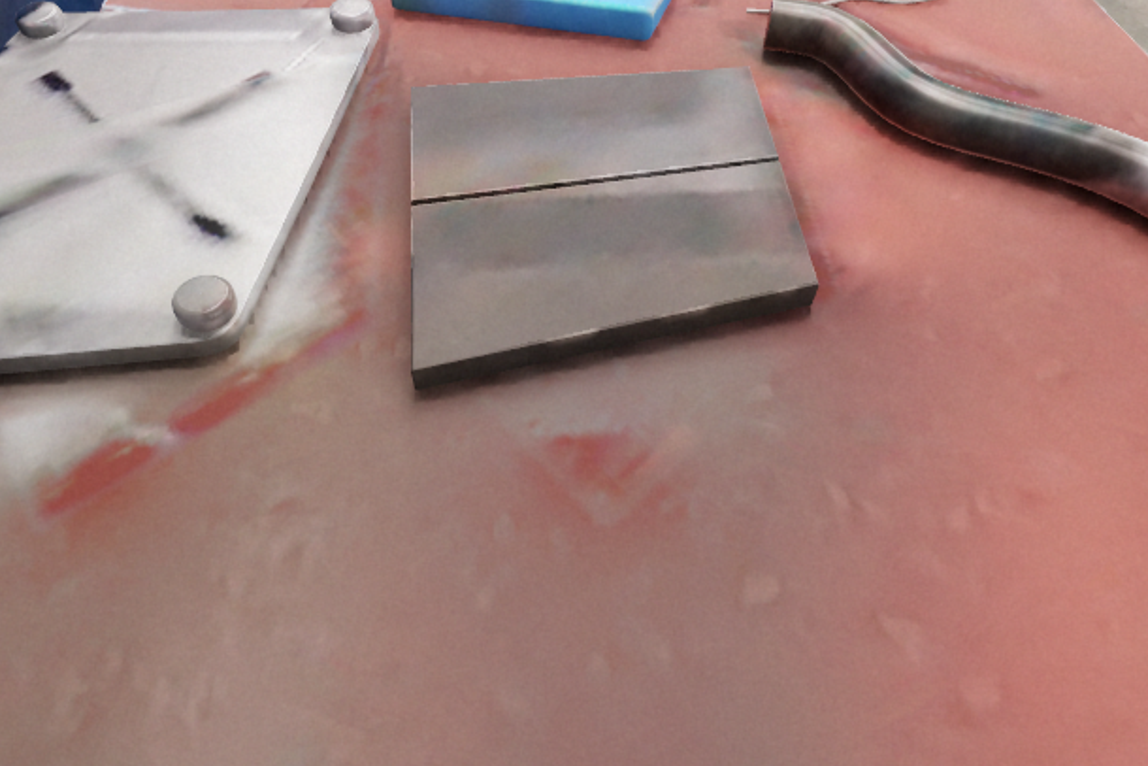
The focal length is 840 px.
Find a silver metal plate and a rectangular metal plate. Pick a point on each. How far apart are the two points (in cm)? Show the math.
Silver metal plate: at (61, 212), depth ≈ 33.4 cm
Rectangular metal plate: at (709, 121), depth ≈ 34.9 cm
Difference across the image ≈ 26.6 cm
Depth difference = 34.9 - 33.4 = 1.5 cm
Straight-line distance = √(difference across the image² + depth difference²) = √(26.6² + 1.5²) = 26.6 cm
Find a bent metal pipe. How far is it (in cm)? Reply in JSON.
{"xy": [862, 48], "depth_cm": 36.1}
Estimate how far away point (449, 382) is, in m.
0.285
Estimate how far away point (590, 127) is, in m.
0.350
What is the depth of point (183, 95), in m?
0.380
